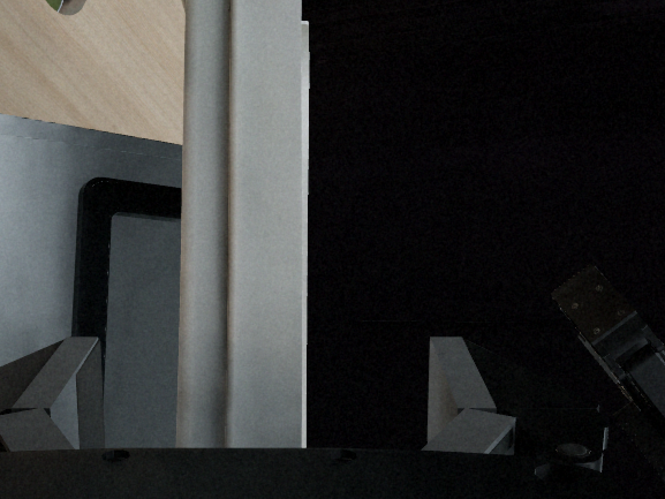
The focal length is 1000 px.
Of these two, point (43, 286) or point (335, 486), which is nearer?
point (335, 486)

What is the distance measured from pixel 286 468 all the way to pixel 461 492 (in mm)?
18

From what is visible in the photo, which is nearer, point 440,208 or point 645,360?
point 645,360

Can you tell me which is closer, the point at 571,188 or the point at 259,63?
the point at 259,63

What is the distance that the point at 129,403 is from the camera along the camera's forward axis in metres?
0.30

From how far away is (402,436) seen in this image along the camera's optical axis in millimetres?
1587

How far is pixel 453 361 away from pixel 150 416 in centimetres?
16.1

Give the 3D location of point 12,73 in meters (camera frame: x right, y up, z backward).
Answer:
(-0.148, 0.081, -0.457)

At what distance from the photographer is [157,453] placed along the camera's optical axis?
0.11 m

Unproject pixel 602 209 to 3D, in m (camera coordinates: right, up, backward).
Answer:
(0.453, 0.068, -1.686)

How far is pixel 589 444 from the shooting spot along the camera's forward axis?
0.471 feet

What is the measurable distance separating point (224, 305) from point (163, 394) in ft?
0.39

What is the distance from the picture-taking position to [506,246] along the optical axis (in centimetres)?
170.8

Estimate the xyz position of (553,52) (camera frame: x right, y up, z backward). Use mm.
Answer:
(401, 357, -1816)

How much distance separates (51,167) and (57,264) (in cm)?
2.7

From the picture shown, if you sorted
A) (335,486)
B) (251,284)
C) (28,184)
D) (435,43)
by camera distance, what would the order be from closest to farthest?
(335,486) → (251,284) → (28,184) → (435,43)

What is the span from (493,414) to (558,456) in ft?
0.05

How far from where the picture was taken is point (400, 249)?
5.772ft

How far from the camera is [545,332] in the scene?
164.9 centimetres

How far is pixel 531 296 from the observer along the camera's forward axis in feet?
5.45

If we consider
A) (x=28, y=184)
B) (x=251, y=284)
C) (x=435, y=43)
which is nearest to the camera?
(x=251, y=284)

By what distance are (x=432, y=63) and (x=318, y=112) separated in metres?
0.24

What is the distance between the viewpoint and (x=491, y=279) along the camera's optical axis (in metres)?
1.70
